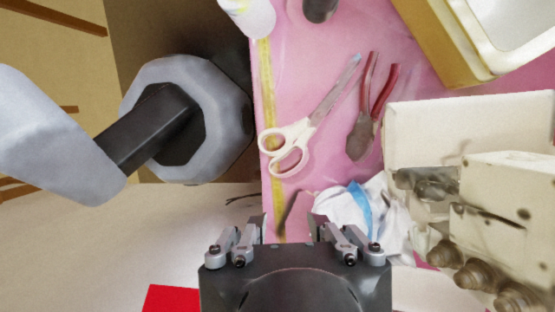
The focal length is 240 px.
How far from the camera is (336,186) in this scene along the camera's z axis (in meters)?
0.364

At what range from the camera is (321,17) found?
12.64 inches

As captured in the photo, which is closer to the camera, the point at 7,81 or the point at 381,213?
the point at 381,213

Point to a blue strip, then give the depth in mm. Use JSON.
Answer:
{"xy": [368, 219], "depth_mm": 307}

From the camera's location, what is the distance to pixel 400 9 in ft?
1.001

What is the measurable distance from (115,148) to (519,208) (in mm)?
906

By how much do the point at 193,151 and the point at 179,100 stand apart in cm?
20.7

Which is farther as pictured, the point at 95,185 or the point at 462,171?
the point at 95,185

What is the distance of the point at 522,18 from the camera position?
23.1 centimetres

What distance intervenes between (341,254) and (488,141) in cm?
25.1

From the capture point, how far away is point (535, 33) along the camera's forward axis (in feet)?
0.759

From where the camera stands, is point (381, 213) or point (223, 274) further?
point (381, 213)

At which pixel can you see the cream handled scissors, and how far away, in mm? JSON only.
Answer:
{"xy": [300, 126], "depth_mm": 370}

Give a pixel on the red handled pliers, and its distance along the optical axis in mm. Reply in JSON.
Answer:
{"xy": [355, 152], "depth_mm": 359}

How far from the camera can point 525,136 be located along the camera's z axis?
24.9cm

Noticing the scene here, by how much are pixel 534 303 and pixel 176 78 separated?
1.003 meters

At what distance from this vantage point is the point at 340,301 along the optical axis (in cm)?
7.4

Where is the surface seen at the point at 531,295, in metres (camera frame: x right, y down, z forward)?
(0.182, 0.100, 0.169)

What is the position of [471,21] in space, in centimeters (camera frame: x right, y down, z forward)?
(19.7, -13.7, 24.0)

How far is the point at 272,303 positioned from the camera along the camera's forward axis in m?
0.071
